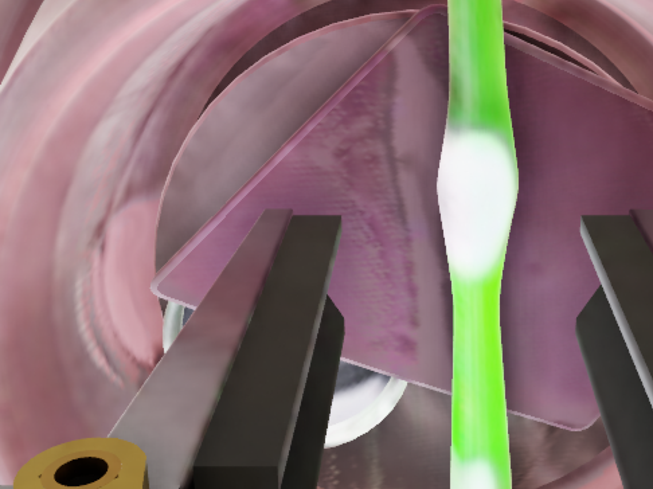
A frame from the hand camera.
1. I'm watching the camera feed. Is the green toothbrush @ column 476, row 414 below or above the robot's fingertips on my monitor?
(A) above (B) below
B
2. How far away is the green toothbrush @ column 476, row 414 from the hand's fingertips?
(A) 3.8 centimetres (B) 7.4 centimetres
A
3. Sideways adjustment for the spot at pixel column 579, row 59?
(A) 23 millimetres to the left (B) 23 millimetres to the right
B
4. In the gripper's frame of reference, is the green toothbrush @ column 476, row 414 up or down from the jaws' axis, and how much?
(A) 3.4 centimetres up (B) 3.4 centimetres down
B
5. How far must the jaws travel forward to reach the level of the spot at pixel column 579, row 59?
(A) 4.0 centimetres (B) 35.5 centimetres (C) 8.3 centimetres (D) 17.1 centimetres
A
